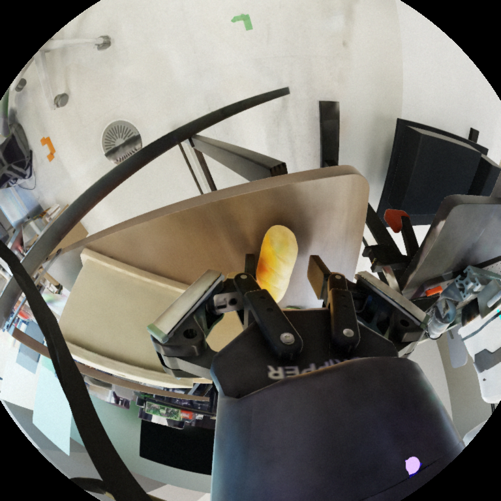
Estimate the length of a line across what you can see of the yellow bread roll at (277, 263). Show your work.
True size ≈ 2.8 cm
Endpoints: (259, 258), (292, 268)
Size in the image = √((292 - 259)² + (268 - 258)²) = 34 px
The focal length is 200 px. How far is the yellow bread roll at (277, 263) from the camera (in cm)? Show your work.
Distance from the camera = focal length × true size / size in the image = 200 × 2.8 / 34 = 16.5 cm
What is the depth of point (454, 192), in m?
0.544
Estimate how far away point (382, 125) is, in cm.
63.8
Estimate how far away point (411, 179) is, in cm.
54.1
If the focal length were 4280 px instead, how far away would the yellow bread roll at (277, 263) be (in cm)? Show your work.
Distance from the camera = focal length × true size / size in the image = 4280 × 2.8 / 34 = 352.5 cm
